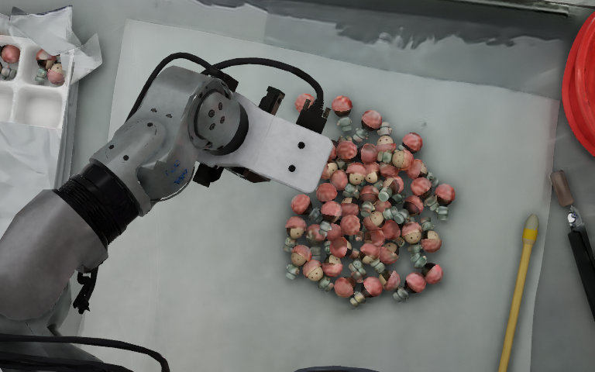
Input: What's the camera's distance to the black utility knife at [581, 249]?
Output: 1.27 meters
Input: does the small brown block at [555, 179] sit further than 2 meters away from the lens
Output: nope
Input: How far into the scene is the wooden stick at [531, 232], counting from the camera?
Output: 1.27 meters
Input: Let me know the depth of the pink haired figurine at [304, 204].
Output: 1.28 meters
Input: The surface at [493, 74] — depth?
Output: 1.30 meters
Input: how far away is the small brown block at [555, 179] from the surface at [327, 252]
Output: 0.22 meters
